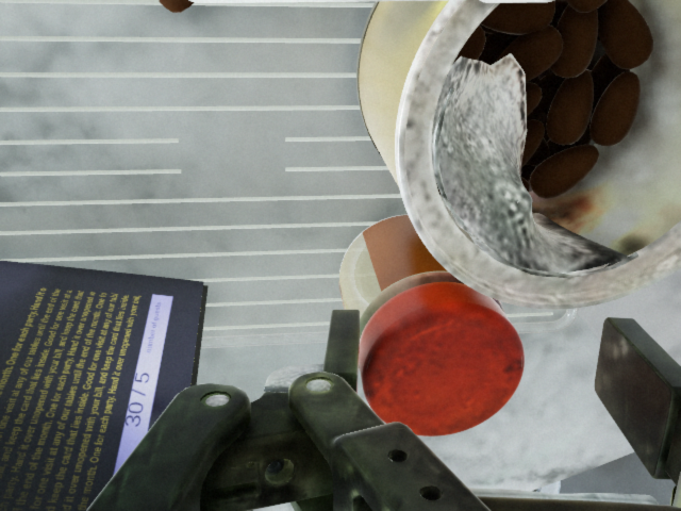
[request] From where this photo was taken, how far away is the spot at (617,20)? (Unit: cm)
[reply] 17.2 cm, roughly.
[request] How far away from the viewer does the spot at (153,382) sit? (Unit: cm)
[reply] About 17.8 cm.
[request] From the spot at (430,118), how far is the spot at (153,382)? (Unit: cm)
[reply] ~10.5 cm
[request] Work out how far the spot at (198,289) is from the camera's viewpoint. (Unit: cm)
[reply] Roughly 21.1 cm from the viewpoint.
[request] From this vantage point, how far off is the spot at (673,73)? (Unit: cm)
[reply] Looks like 17.4 cm.
